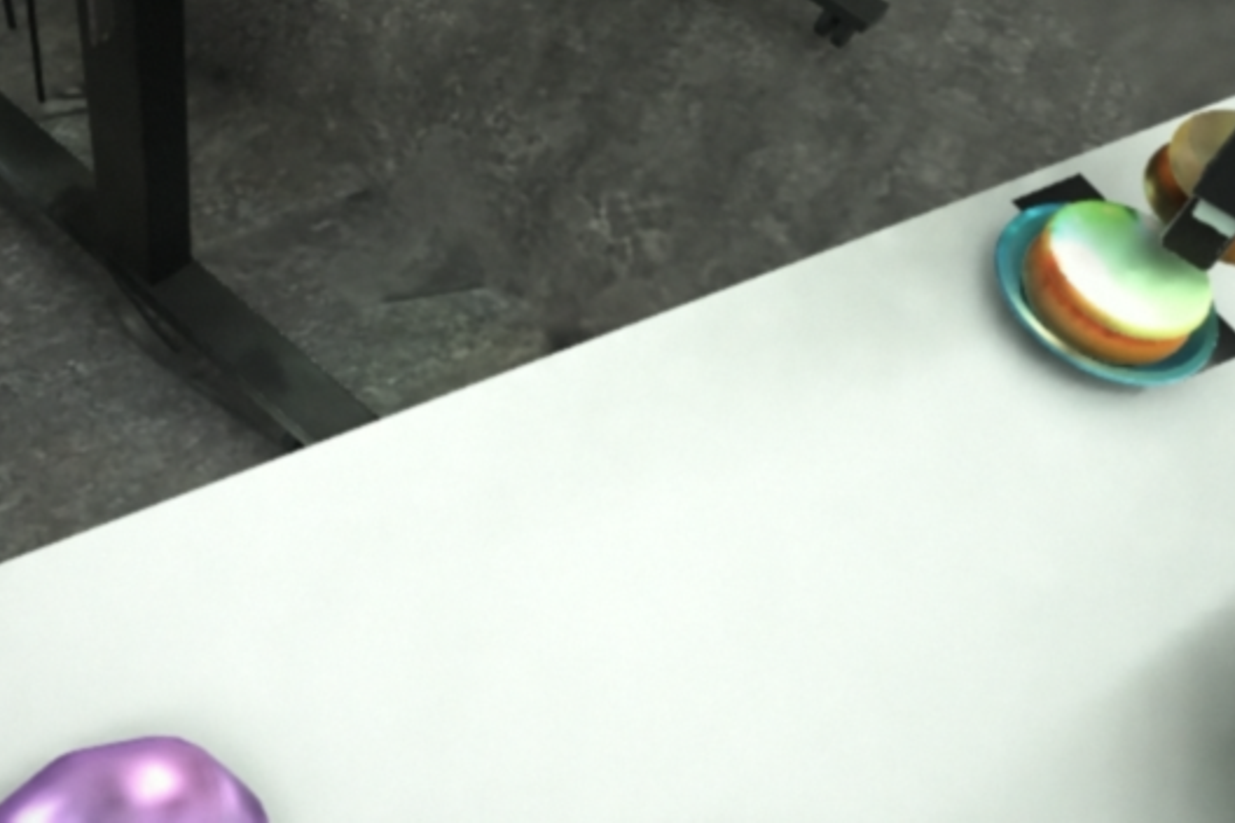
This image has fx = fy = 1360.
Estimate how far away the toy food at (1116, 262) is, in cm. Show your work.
Actual span ~ 7.0 cm
Edges: (1061, 208), (1188, 334)
Apparent span = sqrt((1188 - 1061)**2 + (334 - 208)**2) = 179 px
Distance = focal length * actual span / apparent span = 1360 * 7.0 / 179 = 53.2 cm
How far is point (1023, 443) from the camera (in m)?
0.527
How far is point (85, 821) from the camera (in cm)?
31.4
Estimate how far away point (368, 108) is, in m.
1.674
